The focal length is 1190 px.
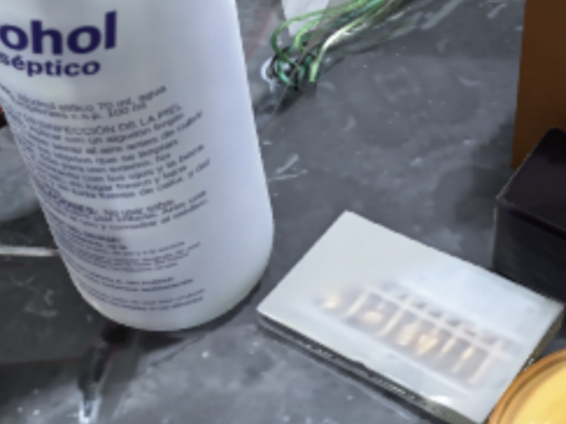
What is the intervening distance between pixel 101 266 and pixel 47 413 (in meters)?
0.06

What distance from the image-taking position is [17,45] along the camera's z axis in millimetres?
353

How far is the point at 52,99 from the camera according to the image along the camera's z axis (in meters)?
0.37

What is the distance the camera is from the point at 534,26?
1.451 ft

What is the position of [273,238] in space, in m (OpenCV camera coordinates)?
(-0.004, 0.011, 0.494)

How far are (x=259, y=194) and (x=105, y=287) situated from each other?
0.221ft

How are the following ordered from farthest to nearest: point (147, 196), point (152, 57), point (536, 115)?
point (536, 115) > point (147, 196) > point (152, 57)

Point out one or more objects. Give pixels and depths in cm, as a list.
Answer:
- flat bit case [441,324]: 44.5 cm

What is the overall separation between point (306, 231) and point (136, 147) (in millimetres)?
129

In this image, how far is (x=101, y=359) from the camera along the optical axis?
1.520 ft

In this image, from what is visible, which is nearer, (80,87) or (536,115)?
(80,87)

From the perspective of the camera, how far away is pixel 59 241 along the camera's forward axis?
0.44 m

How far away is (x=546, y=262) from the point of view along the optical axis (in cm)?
44.3

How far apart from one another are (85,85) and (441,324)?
0.17 meters

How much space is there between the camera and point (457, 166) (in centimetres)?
51.1

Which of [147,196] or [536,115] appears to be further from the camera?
[536,115]

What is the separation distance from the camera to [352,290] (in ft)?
1.51

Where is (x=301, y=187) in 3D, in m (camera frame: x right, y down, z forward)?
(0.008, -0.010, 0.511)
